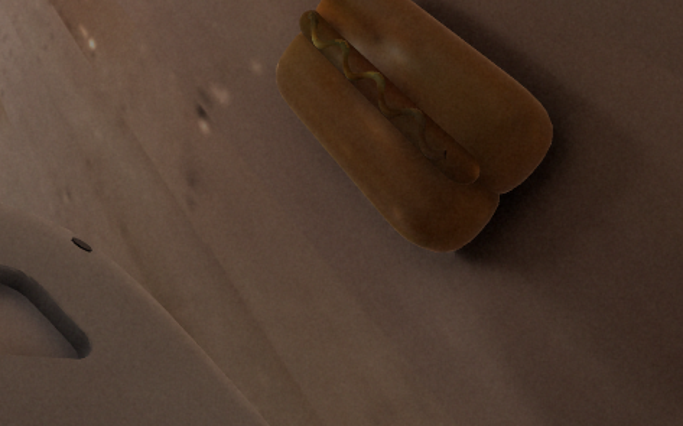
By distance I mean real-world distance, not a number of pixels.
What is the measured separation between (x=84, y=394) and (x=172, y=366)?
1.9 cm

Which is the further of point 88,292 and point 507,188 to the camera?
point 507,188

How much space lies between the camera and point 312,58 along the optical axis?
224 millimetres

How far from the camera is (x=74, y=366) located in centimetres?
8.0

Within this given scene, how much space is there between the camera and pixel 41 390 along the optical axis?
2.84 inches

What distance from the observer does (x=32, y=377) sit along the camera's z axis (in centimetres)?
7.3

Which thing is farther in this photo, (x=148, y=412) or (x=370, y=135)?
(x=370, y=135)

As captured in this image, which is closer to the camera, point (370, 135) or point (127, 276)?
point (127, 276)

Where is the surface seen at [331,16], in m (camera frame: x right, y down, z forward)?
(-0.003, -0.061, 0.223)

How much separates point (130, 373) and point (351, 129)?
12.9cm

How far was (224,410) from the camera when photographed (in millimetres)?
94

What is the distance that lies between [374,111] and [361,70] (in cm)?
1.4

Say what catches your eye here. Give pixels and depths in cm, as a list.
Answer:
- hot dog toy [426,156]: 18.4 cm

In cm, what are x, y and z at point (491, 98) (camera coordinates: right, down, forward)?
(3.7, -2.8, 17.9)

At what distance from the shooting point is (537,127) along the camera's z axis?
7.08 inches

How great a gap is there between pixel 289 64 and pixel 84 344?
158 millimetres

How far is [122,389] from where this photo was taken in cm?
8.2

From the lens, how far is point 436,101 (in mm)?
188
